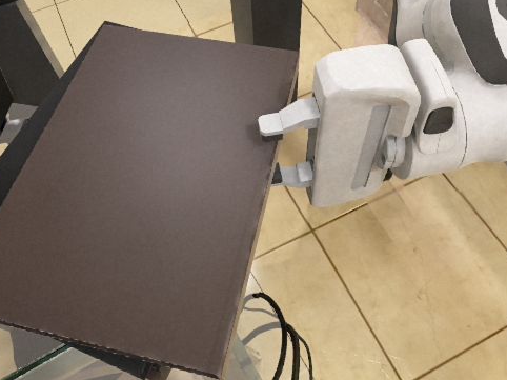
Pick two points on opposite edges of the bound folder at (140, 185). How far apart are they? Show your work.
Physical size ≈ 21.6 cm
Endpoints: (28, 157), (262, 216)
Size in pixels = √((262 - 28)² + (216 - 157)²) = 241 px
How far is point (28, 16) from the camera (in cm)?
98.2
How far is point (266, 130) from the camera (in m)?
0.383
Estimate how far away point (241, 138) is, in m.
0.424
